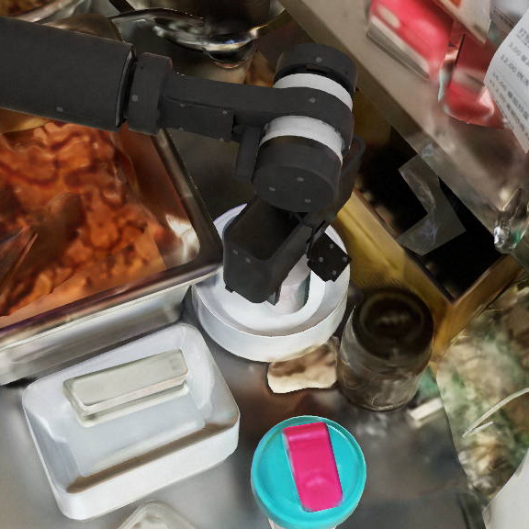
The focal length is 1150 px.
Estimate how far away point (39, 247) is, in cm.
113.6
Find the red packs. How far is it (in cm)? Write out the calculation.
Position in the image: (426, 32)
Endpoints: (398, 46), (437, 4)
Span in the image = √((437 - 398)² + (46 - 4)²) = 57 px
Physical span ≈ 4.6 cm
Distance from the camera = focal length · physical span / span in the image = 1150 · 4.6 / 57 = 92.8 cm
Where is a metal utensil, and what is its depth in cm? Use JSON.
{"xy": [5, 260], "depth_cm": 104.6}
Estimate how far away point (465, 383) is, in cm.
108.5
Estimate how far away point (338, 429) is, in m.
0.95
